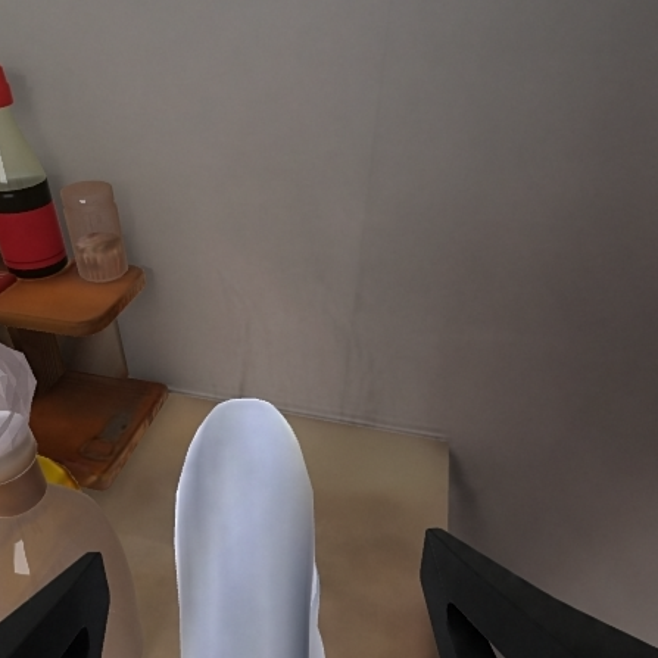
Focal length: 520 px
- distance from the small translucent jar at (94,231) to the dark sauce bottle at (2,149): 8 centimetres
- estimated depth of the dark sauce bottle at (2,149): 36 centimetres
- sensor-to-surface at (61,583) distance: 8 centimetres
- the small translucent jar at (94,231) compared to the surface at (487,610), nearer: the surface at (487,610)
